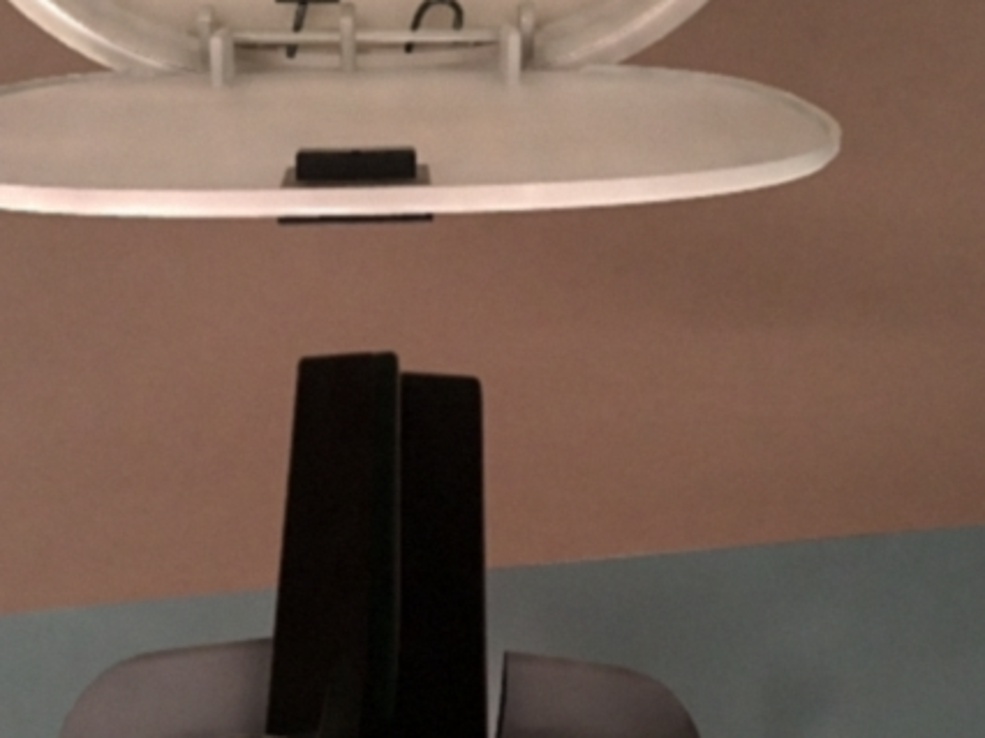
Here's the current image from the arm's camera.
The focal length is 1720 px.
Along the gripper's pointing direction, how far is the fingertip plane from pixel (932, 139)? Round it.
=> 30 centimeters.
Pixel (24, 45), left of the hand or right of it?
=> Left.
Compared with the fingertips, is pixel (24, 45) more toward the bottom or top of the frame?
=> Top.
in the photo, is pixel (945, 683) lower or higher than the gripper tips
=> Lower.
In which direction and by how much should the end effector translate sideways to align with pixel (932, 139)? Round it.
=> 14 centimeters to the right.
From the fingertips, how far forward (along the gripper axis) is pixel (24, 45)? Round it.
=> 29 centimeters.
